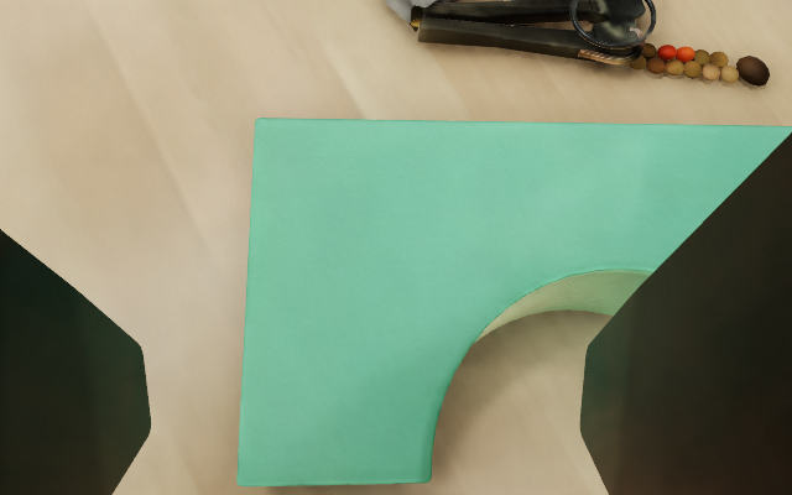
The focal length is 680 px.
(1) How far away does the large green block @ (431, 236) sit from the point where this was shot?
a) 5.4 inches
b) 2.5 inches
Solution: a
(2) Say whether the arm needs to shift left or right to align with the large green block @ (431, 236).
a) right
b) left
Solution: a
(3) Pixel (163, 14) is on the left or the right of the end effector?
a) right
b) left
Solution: b
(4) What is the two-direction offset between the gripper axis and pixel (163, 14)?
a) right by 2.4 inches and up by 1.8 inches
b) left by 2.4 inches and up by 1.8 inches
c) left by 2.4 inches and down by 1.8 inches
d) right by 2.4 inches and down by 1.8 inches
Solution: b
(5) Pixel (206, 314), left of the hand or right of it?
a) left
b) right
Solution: a
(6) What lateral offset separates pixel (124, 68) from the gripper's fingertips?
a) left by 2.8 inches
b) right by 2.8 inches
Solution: a
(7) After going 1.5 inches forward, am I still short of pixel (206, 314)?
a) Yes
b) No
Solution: a
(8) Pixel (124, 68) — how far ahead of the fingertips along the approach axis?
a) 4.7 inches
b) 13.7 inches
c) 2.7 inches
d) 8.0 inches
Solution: a
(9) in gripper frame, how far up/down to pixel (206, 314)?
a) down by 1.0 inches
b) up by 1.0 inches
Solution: a
